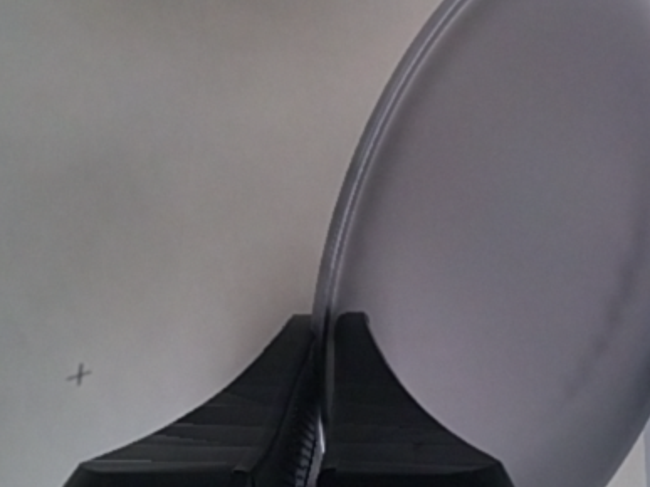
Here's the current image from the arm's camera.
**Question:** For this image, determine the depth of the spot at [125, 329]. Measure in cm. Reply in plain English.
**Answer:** Depth: 25.5 cm.

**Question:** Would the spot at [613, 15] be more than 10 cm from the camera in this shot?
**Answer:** yes

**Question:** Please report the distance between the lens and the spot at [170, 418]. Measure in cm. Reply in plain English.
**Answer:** The camera is 27.9 cm from the spot at [170, 418].

